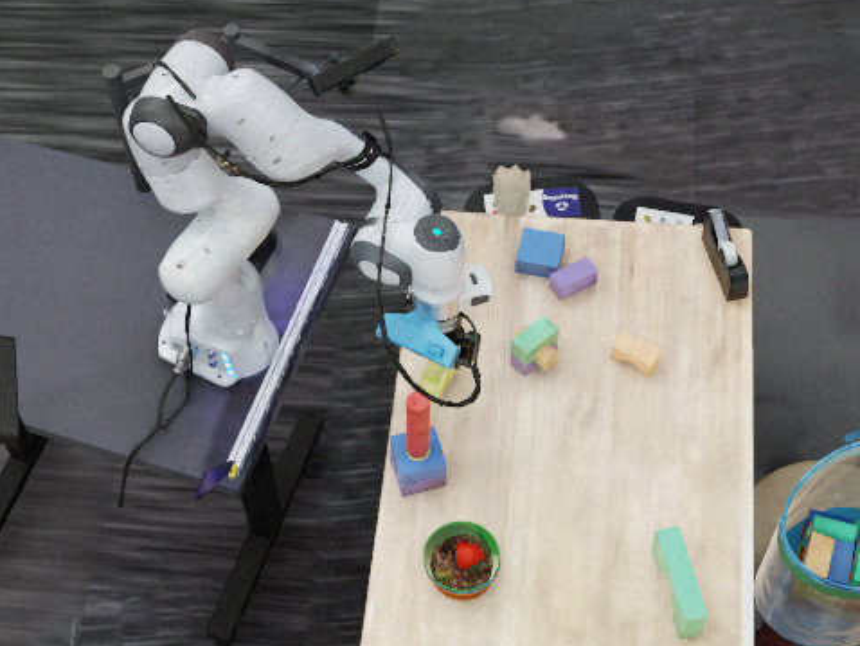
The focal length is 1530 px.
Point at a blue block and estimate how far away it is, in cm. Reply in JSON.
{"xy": [540, 247], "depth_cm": 271.7}
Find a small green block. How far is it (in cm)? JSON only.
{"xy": [522, 351], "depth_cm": 256.7}
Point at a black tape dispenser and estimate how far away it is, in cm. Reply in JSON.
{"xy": [722, 254], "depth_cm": 265.6}
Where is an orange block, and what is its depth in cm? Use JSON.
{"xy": [645, 362], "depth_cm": 257.0}
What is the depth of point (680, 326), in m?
2.646
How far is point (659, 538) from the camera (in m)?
2.358
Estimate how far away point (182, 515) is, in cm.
365.4
